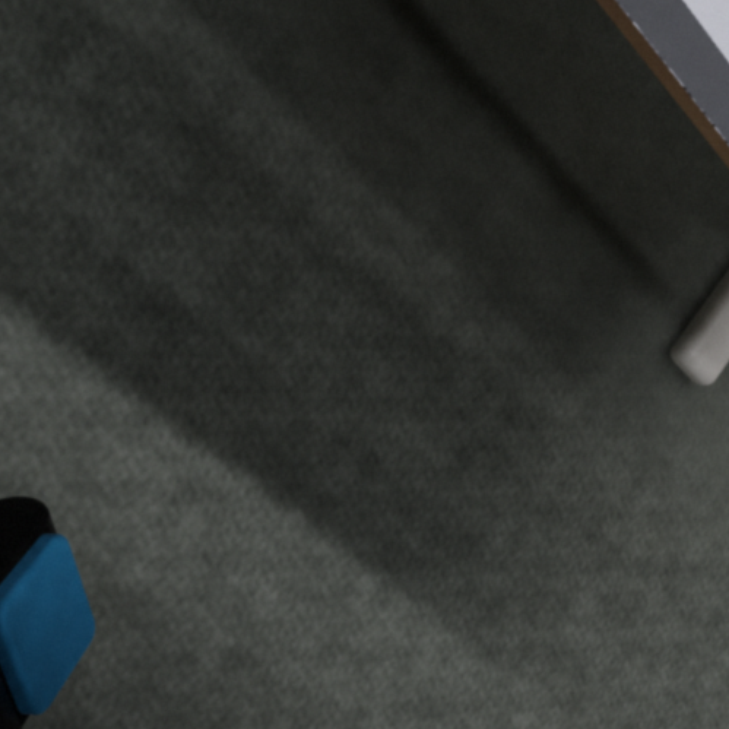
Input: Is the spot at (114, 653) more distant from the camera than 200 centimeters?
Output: nope
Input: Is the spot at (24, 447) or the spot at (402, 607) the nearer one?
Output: spot at (24, 447)
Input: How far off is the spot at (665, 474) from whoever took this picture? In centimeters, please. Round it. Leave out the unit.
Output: 101
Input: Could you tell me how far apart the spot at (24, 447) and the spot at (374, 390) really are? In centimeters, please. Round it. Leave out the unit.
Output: 33
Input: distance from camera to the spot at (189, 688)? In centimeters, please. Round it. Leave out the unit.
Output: 83
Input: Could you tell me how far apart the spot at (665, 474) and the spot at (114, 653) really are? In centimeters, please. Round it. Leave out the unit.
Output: 64
